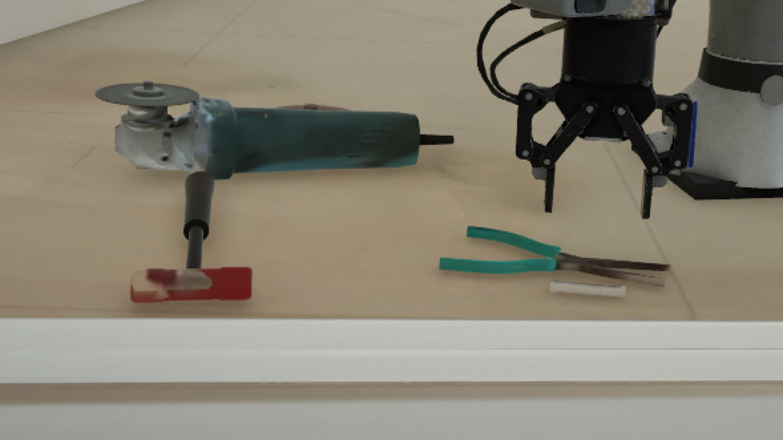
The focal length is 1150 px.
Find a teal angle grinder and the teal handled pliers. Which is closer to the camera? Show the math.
Teal angle grinder: at (271, 132), depth ~ 122.4 cm
Teal handled pliers: at (584, 266), depth ~ 101.4 cm
Depths: 101.4 < 122.4
Answer: teal handled pliers
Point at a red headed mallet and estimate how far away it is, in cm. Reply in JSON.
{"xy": [150, 291], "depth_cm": 88.0}
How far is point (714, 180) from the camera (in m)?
1.265
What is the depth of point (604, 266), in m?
1.029
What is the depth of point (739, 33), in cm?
125.1
